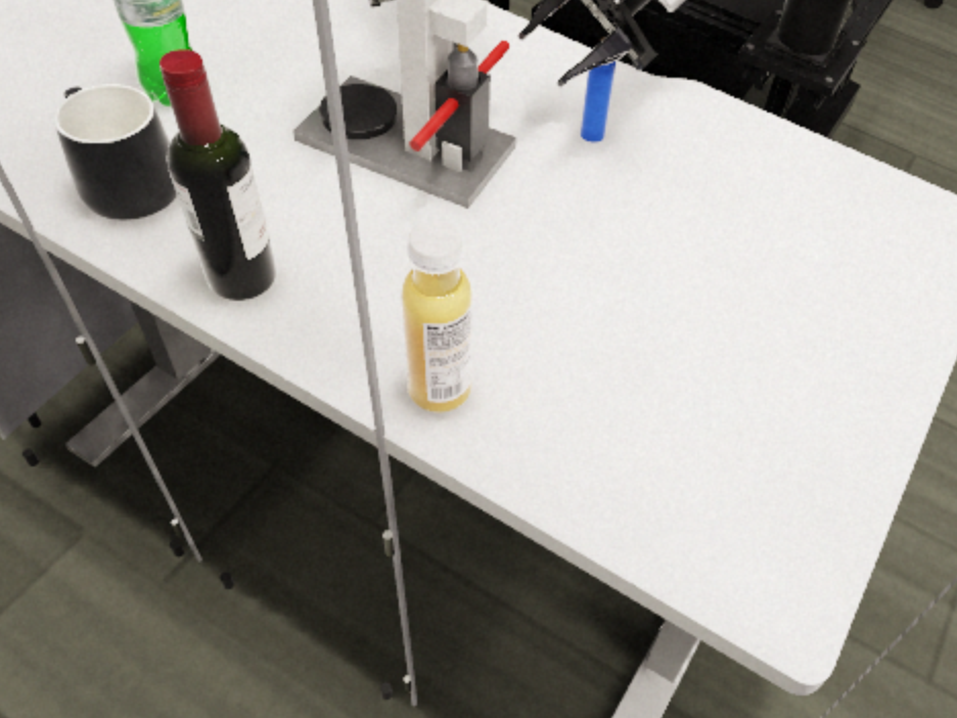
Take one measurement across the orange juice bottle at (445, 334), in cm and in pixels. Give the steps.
Physical size ~ 5.1 cm
Endpoints: (404, 334), (472, 334)
Size in pixels = 472 - 404 = 68 px
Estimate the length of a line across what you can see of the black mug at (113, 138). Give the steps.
Physical size ~ 12.5 cm
Endpoints: (97, 86), (138, 218)
Size in pixels = sqrt((138 - 97)**2 + (218 - 86)**2) = 138 px
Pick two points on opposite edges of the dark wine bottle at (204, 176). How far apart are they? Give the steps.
Physical size ~ 6.3 cm
Endpoints: (173, 187), (251, 162)
Size in pixels = sqrt((251 - 173)**2 + (187 - 162)**2) = 82 px
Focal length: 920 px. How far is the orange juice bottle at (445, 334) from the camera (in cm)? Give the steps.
Depth = focal length * physical size / size in pixels = 920 * 5.1 / 68 = 69.0 cm
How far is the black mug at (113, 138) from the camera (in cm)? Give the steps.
Depth = focal length * physical size / size in pixels = 920 * 12.5 / 138 = 83.3 cm
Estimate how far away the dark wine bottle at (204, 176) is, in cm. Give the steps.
Depth = focal length * physical size / size in pixels = 920 * 6.3 / 82 = 70.7 cm
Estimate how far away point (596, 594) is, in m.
1.482
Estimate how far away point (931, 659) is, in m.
1.480
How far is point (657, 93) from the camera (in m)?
1.098
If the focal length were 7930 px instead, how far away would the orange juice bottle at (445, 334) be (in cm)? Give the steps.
Depth = focal length * physical size / size in pixels = 7930 * 5.1 / 68 = 594.8 cm
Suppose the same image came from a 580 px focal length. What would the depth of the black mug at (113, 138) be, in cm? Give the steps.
Depth = focal length * physical size / size in pixels = 580 * 12.5 / 138 = 52.5 cm
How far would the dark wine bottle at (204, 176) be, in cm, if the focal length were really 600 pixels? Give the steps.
Depth = focal length * physical size / size in pixels = 600 * 6.3 / 82 = 46.1 cm
